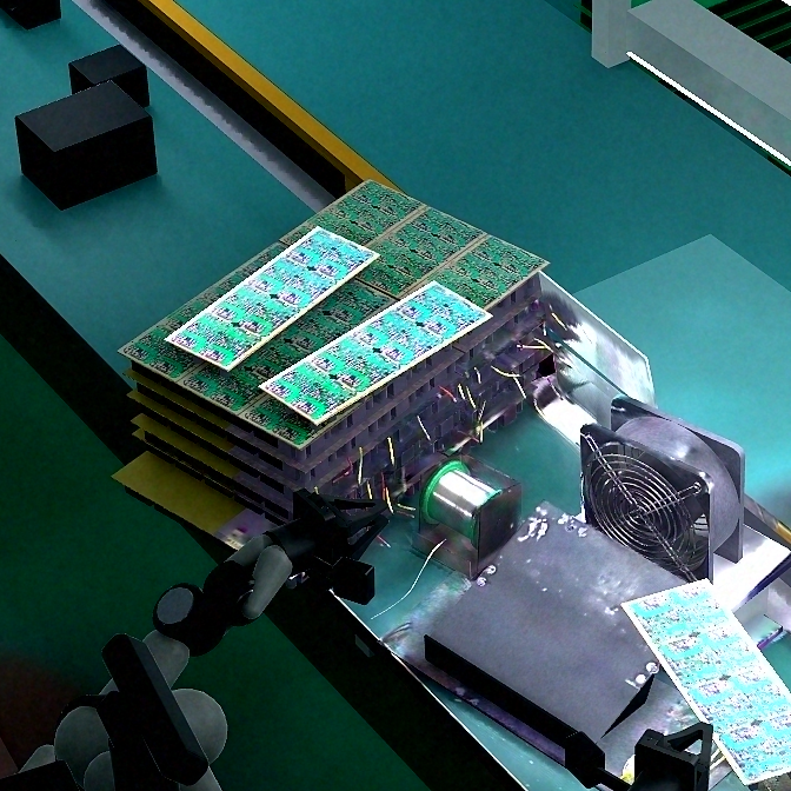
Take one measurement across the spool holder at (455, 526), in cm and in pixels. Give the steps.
True span ≈ 13.0 cm
Edge pixels: (438, 561), (488, 466)
Apparent span = sqrt((488 - 438)^2 + (561 - 466)^2) = 107 px
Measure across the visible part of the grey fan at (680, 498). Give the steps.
True span ≈ 20.3 cm
Edge pixels: (580, 454), (743, 527)
Apparent span = sqrt((743 - 580)^2 + (527 - 454)^2) = 179 px
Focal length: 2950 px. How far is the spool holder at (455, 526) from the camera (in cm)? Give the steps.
Depth = focal length * true span / apparent span = 2950 * 13.0 / 107 = 358.4 cm
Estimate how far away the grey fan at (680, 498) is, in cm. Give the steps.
Depth = focal length * true span / apparent span = 2950 * 20.3 / 179 = 334.6 cm
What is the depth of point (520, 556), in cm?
342.9
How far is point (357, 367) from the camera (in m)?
3.51
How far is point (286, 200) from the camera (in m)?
4.16
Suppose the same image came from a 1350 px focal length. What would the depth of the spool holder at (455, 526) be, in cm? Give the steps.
Depth = focal length * true span / apparent span = 1350 * 13.0 / 107 = 164.0 cm
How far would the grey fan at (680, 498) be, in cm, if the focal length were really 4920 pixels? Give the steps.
Depth = focal length * true span / apparent span = 4920 * 20.3 / 179 = 558.0 cm
